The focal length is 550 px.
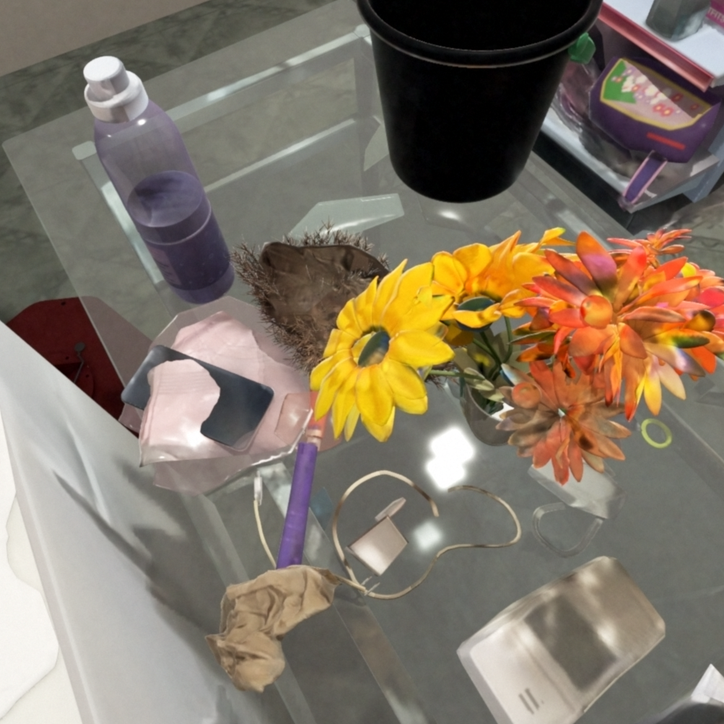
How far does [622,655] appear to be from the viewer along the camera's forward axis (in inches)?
16.91

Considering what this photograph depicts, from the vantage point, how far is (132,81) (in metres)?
0.442

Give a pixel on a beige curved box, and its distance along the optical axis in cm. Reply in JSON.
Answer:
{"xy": [598, 634], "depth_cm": 43.5}

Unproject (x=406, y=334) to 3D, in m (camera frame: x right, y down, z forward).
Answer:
(0.029, -0.018, 0.358)

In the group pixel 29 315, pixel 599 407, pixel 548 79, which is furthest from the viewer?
pixel 29 315

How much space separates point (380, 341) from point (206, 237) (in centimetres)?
28.3

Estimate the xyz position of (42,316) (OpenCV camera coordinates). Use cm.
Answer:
(-88.8, -12.6, 154.3)

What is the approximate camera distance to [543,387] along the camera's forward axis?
0.346 m

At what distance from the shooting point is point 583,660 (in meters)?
0.424

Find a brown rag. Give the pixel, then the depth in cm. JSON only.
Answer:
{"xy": [294, 590], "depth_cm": 45.9}

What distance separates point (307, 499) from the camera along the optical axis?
512 millimetres

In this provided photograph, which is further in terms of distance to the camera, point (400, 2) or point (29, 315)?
point (29, 315)

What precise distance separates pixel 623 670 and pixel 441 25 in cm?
71.7

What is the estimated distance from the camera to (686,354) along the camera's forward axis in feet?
0.904

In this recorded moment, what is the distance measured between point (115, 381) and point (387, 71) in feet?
3.747

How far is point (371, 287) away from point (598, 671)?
1.112 ft

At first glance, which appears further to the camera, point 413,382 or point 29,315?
point 29,315

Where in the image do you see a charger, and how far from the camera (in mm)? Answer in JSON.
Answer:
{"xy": [383, 542], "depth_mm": 490}

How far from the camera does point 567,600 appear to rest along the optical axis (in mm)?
445

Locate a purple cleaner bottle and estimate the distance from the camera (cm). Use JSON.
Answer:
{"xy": [143, 186], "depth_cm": 48.5}

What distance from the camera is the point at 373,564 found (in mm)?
482
